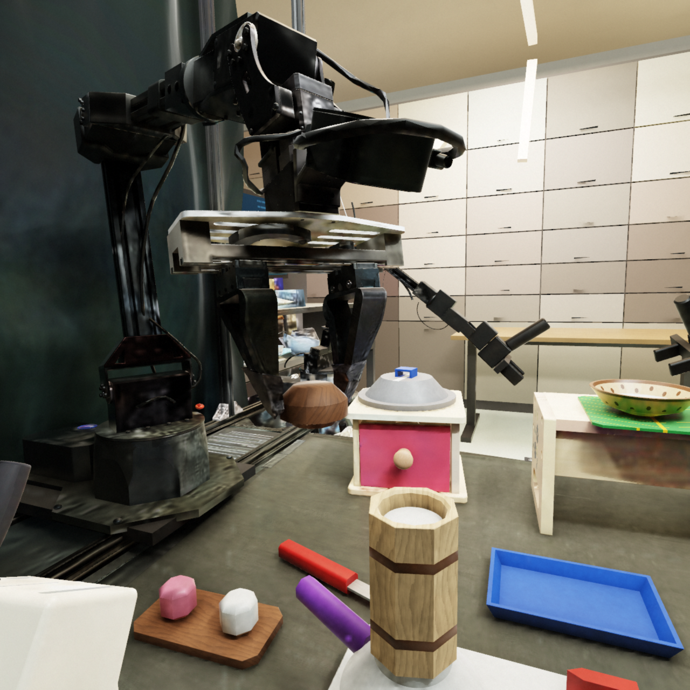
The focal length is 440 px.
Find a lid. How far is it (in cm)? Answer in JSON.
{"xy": [413, 387], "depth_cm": 58.0}
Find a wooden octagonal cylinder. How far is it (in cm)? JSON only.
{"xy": [409, 584], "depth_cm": 20.0}
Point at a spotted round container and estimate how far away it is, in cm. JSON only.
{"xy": [637, 395], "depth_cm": 49.1}
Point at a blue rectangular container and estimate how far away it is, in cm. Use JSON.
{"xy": [627, 602], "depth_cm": 36.2}
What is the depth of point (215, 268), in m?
0.265
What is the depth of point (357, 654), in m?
0.242
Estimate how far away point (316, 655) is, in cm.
32.0
